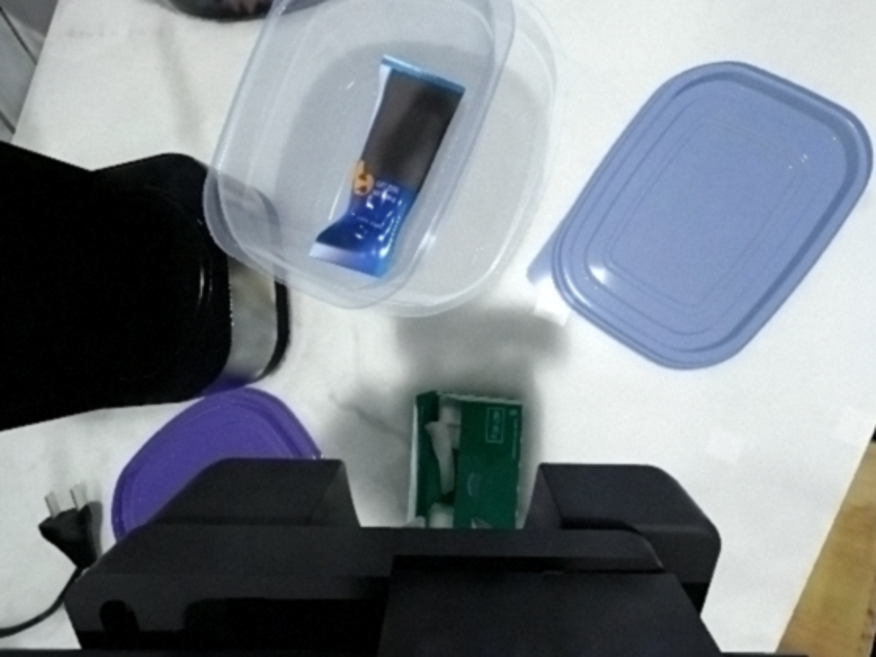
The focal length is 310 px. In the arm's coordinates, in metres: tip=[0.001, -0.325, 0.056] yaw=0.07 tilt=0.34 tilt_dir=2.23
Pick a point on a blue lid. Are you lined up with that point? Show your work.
Blue lid: at (745, 145)
Spot straight below the gripper: (465, 477)
Offset right in the image: about 0.145 m
Offset up in the image: about 0.185 m
Image right, in the arm's axes = (cos(yaw), sin(yaw)) = (cos(0.07), sin(0.07)) = (0.998, 0.070)
Image up, in the arm's axes = (-sin(yaw), cos(yaw)) = (-0.070, 0.998)
Move = offset right * image right + offset up * image up = 0.145 * (0.998, 0.070) + 0.185 * (-0.070, 0.998) = (0.132, 0.195) m
Goal = tip + move = (0.001, -0.325) + (0.132, 0.195) = (0.133, -0.130) m
Distance to move = sqrt(0.132^2 + 0.195^2) = 0.235 m
Lined up (within 0.02 m)? 0.235 >= 0.02, so no
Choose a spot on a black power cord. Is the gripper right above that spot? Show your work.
Black power cord: at (76, 540)
Spot straight below the gripper: (465, 477)
Offset right in the image: about -0.281 m
Offset up in the image: about -0.076 m
Image right, in the arm's axes = (cos(yaw), sin(yaw)) = (cos(0.07), sin(0.07)) = (0.998, 0.070)
Image up, in the arm's axes = (-sin(yaw), cos(yaw)) = (-0.070, 0.998)
Move = offset right * image right + offset up * image up = -0.281 * (0.998, 0.070) + (-0.076) * (-0.070, 0.998) = (-0.275, -0.096) m
Goal = tip + move = (0.001, -0.325) + (-0.275, -0.096) = (-0.274, -0.421) m
Distance to move = sqrt((-0.275)^2 + (-0.096)^2) = 0.291 m
Lined up (within 0.02 m)? 0.291 >= 0.02, so no
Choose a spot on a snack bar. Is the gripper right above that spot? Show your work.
Snack bar: at (422, 102)
Spot straight below the gripper: (465, 477)
Offset right in the image: about -0.030 m
Offset up in the image: about 0.214 m
Image right, in the arm's axes = (cos(yaw), sin(yaw)) = (cos(0.07), sin(0.07)) = (0.998, 0.070)
Image up, in the arm's axes = (-sin(yaw), cos(yaw)) = (-0.070, 0.998)
Move = offset right * image right + offset up * image up = -0.030 * (0.998, 0.070) + 0.214 * (-0.070, 0.998) = (-0.045, 0.211) m
Goal = tip + move = (0.001, -0.325) + (-0.045, 0.211) = (-0.044, -0.114) m
Distance to move = sqrt((-0.045)^2 + 0.211^2) = 0.216 m
Lined up (within 0.02 m)? 0.216 >= 0.02, so no
